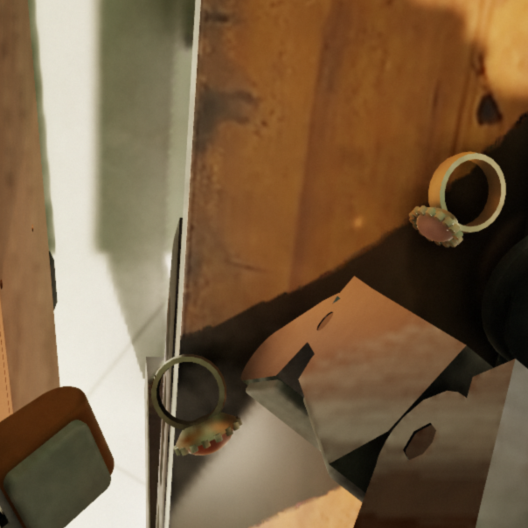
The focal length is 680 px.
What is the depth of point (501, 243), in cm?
19.7
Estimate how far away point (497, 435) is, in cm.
6.6
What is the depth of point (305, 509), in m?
0.225
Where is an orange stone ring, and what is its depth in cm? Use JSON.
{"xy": [218, 426], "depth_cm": 18.7}
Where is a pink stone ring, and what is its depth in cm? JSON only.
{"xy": [434, 220], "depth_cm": 17.9}
